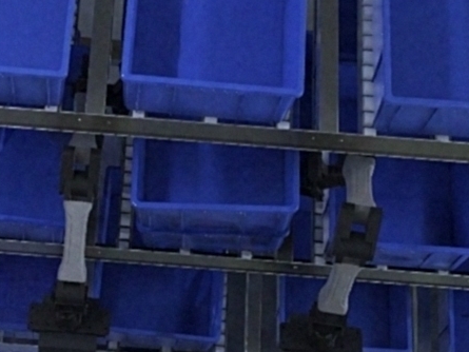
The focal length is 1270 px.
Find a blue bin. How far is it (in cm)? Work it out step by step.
Pixel: (246, 237)
Edges: (141, 234), (283, 238)
Size in pixels = √((283 - 141)² + (238 - 234)²) = 142 px
Real size ≈ 34.5 cm
Depth = focal length · real size / size in pixels = 1270 · 34.5 / 142 = 308.6 cm
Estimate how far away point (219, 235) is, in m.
3.050
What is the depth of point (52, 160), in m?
3.278
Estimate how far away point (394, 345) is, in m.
3.650
